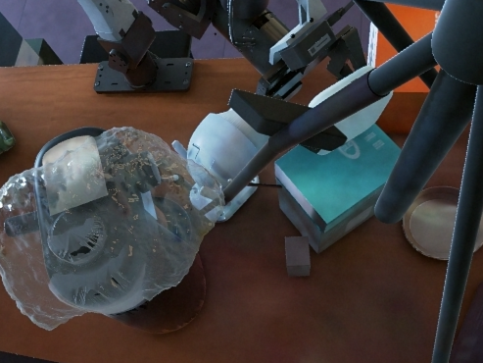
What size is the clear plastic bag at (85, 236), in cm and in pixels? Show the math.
Real size: about 26.9 cm
Edge pixels: (2, 279), (210, 172)
Apparent size = sqrt((210 - 2)^2 + (279 - 172)^2) = 234 px
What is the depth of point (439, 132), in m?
0.290
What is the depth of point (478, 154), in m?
0.258
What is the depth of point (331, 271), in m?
0.660
